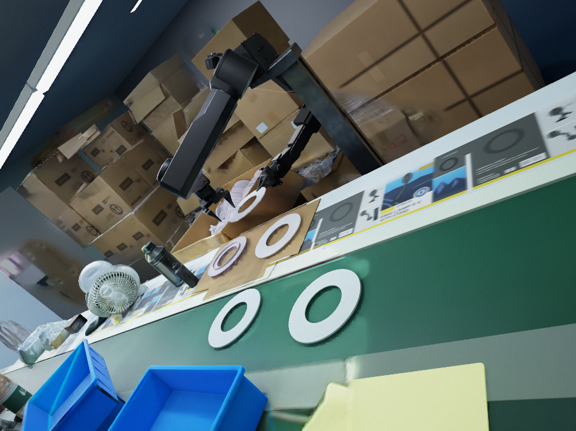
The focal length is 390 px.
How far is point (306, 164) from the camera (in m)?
2.493
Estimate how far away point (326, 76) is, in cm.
219.7
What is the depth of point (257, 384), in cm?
83.0
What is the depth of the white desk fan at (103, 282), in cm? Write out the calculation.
Physical size ≈ 27.7 cm
Edge pixels: (85, 267), (130, 306)
Apparent size = sqrt((130 - 85)^2 + (306 - 267)^2) = 60 px
Depth = focal length * physical size / apparent size = 390 * 27.7 / 60 = 180.1 cm
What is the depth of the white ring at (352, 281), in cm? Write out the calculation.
Physical size ≈ 19.6 cm
Edge pixels: (293, 338), (356, 274)
Apparent size = sqrt((356 - 293)^2 + (338 - 274)^2) = 90 px
Depth = focal length * physical size / apparent size = 390 * 19.6 / 90 = 84.9 cm
